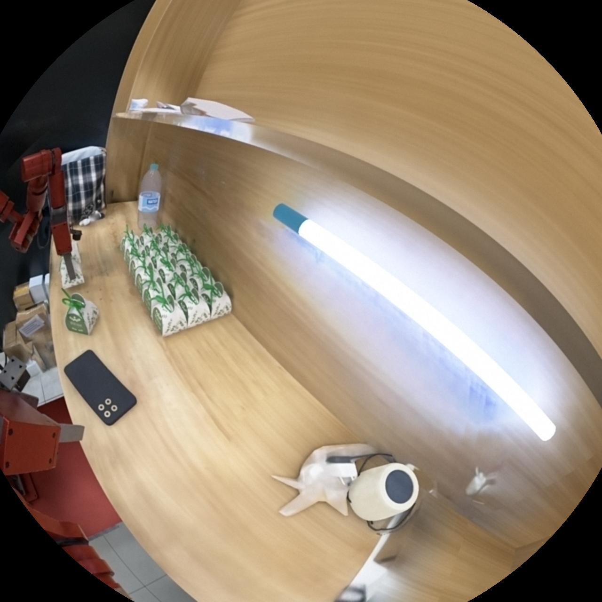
[INFO] camera-to-clear water bottle located at (147, 208) distance: 745 mm
[INFO] measured distance the black phone located at (102, 385) to the brown parcel located at (36, 322): 951 mm
[INFO] the black phone located at (102, 385) depth (from camera): 330 mm
[INFO] more remote of the cream rounded cylinder located at (401, 487) and the brown parcel located at (36, 322): the brown parcel
[INFO] true distance the small green gift box located at (80, 318) to the clear water bottle located at (147, 208): 562 mm
[INFO] foreground pick, point (162, 235) vs the small green gift box located at (80, 318): the small green gift box located at (80, 318)
[INFO] lens-to-point (45, 364) distance: 743 mm
[INFO] estimated depth of point (88, 215): 673 mm
